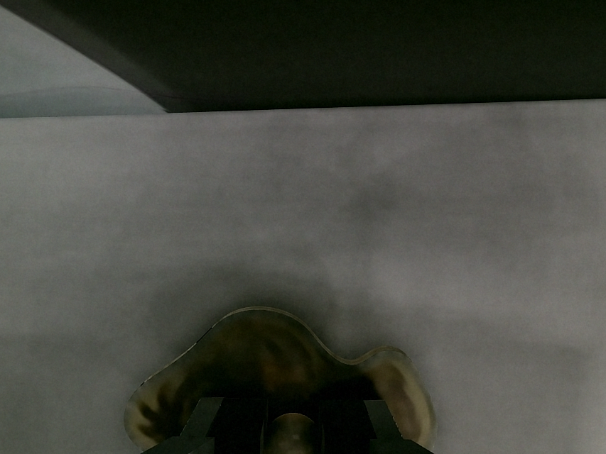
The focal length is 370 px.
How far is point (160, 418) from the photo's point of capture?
8.5 cm

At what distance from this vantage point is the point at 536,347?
11.3 cm

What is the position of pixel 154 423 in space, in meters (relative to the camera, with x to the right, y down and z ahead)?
(-0.034, 0.045, 0.085)

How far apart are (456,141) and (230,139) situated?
0.068 meters

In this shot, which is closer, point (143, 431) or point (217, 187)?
point (143, 431)

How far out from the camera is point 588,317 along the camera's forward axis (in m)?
0.113

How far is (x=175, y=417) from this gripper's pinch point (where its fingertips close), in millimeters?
27

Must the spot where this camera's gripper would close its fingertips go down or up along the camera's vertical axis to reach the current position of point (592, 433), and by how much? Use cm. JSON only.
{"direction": "down", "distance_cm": 1.9}

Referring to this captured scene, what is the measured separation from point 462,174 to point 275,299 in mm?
68

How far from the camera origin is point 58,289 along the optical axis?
4.31 inches

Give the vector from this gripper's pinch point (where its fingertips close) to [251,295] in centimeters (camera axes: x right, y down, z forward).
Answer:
(-1.3, -2.6, 2.6)

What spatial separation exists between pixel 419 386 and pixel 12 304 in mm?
116

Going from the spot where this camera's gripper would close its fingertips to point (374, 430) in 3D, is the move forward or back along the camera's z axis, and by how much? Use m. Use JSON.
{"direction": "back", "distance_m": 0.017}

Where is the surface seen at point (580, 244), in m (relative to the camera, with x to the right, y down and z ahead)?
(0.086, 0.005, 0.112)

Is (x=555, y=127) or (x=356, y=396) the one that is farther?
(x=555, y=127)

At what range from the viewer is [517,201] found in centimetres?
11.1

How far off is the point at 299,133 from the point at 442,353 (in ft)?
0.265

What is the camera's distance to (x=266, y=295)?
111mm

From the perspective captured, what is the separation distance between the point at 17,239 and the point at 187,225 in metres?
0.049

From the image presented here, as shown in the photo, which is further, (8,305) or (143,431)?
(8,305)

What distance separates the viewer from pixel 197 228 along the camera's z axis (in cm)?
10.9

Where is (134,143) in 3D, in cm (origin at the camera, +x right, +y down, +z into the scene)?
(-4.9, -2.4, 10.8)

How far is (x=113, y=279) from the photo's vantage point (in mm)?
110

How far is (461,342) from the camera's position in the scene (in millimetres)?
112

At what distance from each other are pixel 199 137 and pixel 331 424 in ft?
0.272
